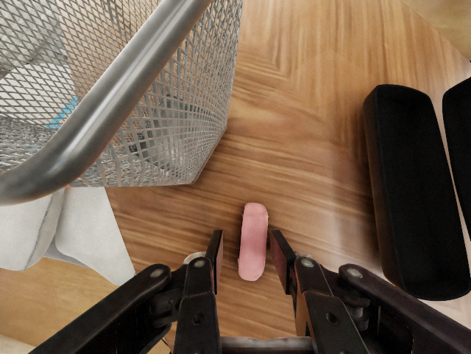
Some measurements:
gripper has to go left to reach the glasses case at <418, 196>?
No.

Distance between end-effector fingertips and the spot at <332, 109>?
Approximately 6 inches.

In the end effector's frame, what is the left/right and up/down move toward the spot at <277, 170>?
Right by 1 inch and up by 2 inches.

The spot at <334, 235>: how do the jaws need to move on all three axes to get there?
Right by 3 inches, up by 0 inches and forward by 0 inches.

